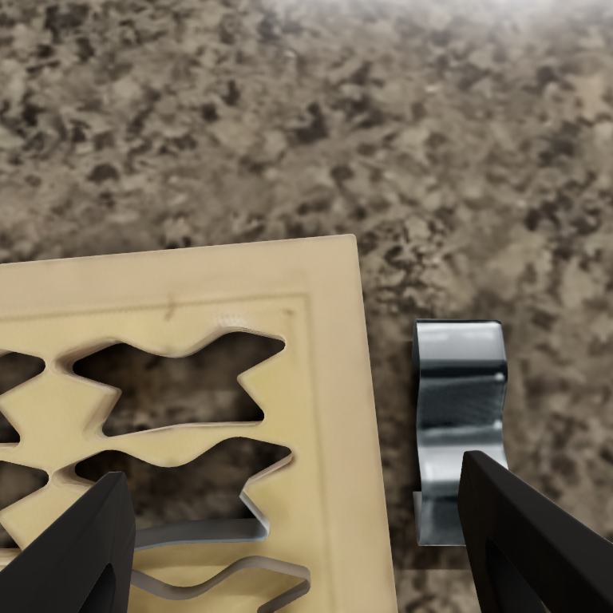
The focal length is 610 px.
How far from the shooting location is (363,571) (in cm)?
15.4

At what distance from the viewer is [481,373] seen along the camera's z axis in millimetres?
165

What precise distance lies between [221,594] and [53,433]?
0.059 m

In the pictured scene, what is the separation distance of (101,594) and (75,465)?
8.2 cm

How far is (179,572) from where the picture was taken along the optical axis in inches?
6.02

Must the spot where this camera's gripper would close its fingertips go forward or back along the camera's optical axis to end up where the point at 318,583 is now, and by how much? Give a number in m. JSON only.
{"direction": "forward", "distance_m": 0.043}

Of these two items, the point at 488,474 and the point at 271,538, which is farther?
the point at 271,538

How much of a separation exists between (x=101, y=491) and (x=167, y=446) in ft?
0.198

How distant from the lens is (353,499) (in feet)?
0.512

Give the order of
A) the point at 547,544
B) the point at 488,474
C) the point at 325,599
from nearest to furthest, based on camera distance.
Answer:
1. the point at 547,544
2. the point at 488,474
3. the point at 325,599

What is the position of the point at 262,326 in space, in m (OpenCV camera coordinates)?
(-0.012, 0.005, 0.161)

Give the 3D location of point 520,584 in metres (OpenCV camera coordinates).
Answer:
(0.034, 0.044, 0.097)

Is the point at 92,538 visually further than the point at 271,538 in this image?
No

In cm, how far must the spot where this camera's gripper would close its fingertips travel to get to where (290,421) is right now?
4.8

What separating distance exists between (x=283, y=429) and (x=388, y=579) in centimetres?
4.5

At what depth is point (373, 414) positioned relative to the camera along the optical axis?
6.25 inches

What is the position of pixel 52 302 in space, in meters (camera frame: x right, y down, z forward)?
(-0.067, -0.001, 0.161)

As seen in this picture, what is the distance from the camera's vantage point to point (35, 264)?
0.162 meters

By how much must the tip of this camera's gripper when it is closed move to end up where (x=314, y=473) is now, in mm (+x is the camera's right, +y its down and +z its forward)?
(4, 10, 46)

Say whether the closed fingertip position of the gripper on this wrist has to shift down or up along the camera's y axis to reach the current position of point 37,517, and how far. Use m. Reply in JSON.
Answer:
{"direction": "down", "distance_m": 0.020}

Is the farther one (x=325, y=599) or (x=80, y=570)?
(x=325, y=599)

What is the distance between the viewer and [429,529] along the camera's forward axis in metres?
0.162

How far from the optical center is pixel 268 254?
16.3 cm

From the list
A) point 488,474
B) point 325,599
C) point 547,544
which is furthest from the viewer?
point 325,599

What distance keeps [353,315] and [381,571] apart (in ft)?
0.213

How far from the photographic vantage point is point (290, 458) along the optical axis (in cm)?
16.2

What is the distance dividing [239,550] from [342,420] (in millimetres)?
41
